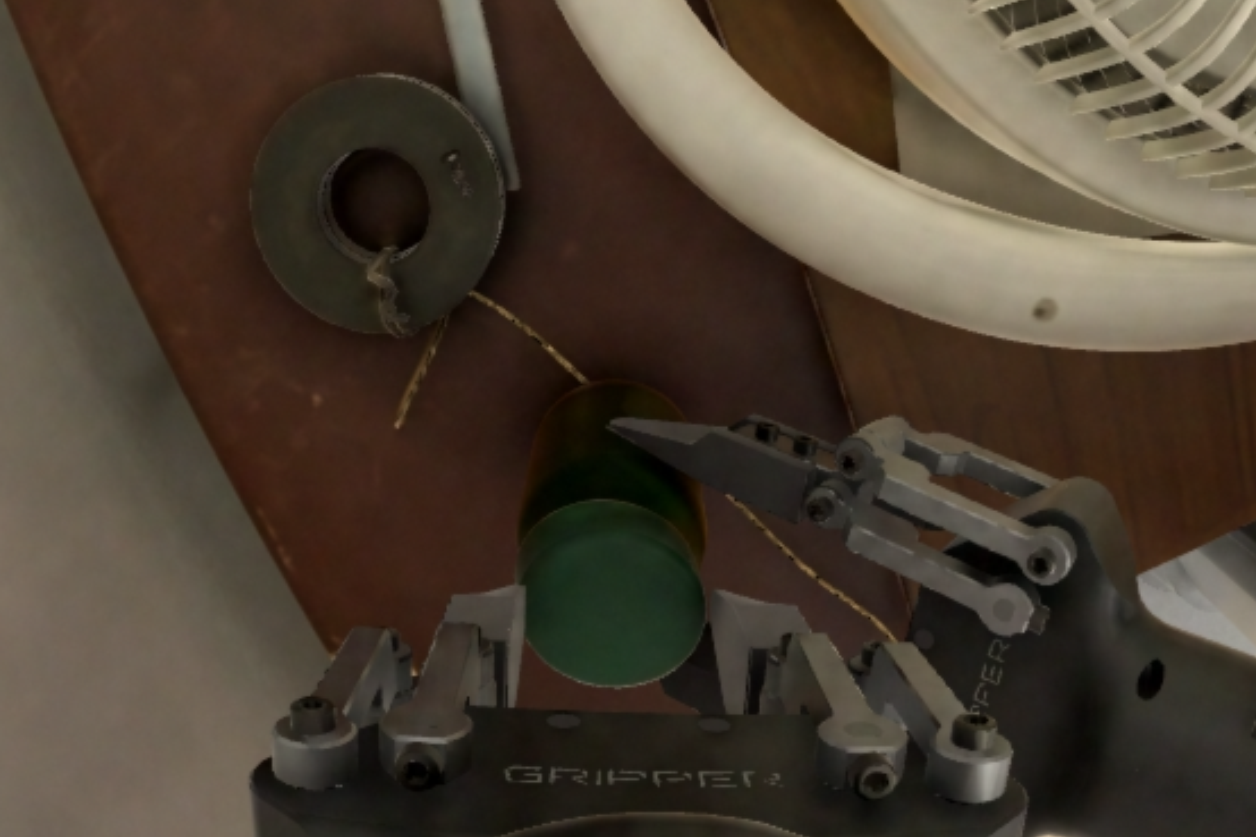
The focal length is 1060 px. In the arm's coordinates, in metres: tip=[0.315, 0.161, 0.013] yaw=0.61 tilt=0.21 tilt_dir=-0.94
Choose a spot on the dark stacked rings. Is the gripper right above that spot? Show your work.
Dark stacked rings: pixel (386, 105)
Where the gripper would land: (613, 454)
Error right in the picture: about -0.063 m
Error up in the picture: about 0.100 m
Picture right, in the arm's axes = (cos(yaw), sin(yaw)) = (cos(0.61), sin(0.61)) = (0.820, 0.573)
Picture up, in the arm's axes = (-sin(yaw), cos(yaw)) = (-0.573, 0.820)
Move = error right * picture right + error up * picture up = -0.063 * (0.820, 0.573) + 0.100 * (-0.573, 0.820) = (-0.109, 0.046) m
New position = tip + move = (0.315, 0.161) + (-0.109, 0.046) = (0.206, 0.207) m
Distance to move = sqrt((-0.109)^2 + 0.046^2) = 0.118 m
Lined up (within 0.02 m)? 0.118 >= 0.02, so no
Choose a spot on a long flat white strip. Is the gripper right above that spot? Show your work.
Long flat white strip: pixel (465, 62)
Where the gripper would land: (613, 454)
Error right in the picture: about -0.044 m
Error up in the picture: about 0.111 m
Picture right, in the arm's axes = (cos(yaw), sin(yaw)) = (cos(0.61), sin(0.61)) = (0.820, 0.573)
Picture up, in the arm's axes = (-sin(yaw), cos(yaw)) = (-0.573, 0.820)
Move = error right * picture right + error up * picture up = -0.044 * (0.820, 0.573) + 0.111 * (-0.573, 0.820) = (-0.100, 0.066) m
New position = tip + move = (0.315, 0.161) + (-0.100, 0.066) = (0.215, 0.227) m
Distance to move = sqrt((-0.100)^2 + 0.066^2) = 0.120 m
Lined up (within 0.02 m)? 0.120 >= 0.02, so no
